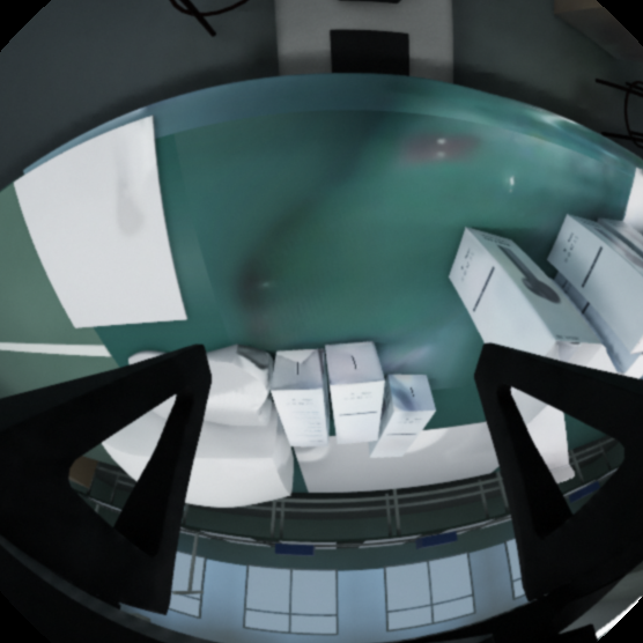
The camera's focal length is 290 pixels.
Input: What's the z-distance of the white box @ [584, 259] from the camera? Answer in a sentence.
Output: The white box @ [584, 259] has a depth from the camera of 0.234 metres.
Input: Is pixel [252, 96] in front of pixel [337, 213], as seen from the camera? Write 1 for yes and 0 for no.
Output: 1
Input: is pixel [446, 399] nearer to camera compared to pixel [184, 315]
Write 1 for yes and 0 for no.
Output: 0
